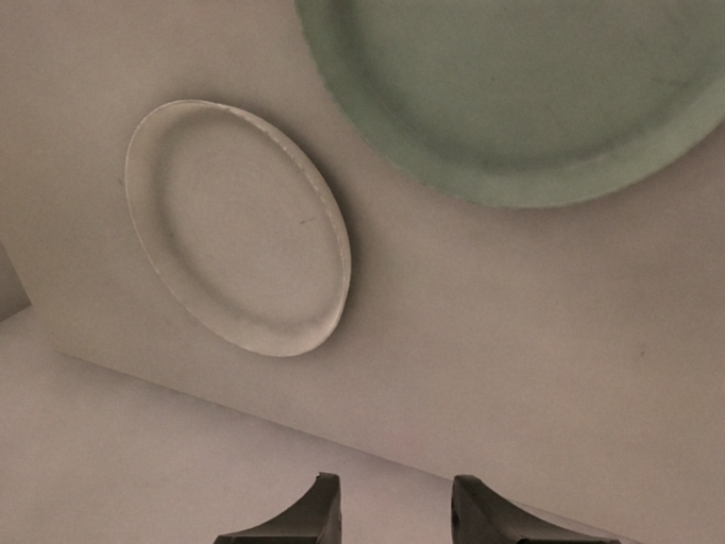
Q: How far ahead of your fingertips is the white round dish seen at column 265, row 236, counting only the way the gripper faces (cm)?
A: 23 cm ahead.
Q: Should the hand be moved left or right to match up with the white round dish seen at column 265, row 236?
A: I'd say left.
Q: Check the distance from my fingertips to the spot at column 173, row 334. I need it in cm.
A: Roughly 39 cm.
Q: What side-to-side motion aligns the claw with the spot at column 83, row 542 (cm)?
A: My estimate is 21 cm left.
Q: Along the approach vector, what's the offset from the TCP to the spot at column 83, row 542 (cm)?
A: About 24 cm, forward only.
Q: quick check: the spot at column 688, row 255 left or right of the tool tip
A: It's right for the spot at column 688, row 255.
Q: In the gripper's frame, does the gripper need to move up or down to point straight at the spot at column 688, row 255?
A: You'd move up.
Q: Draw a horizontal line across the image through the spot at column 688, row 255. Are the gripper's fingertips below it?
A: Yes.
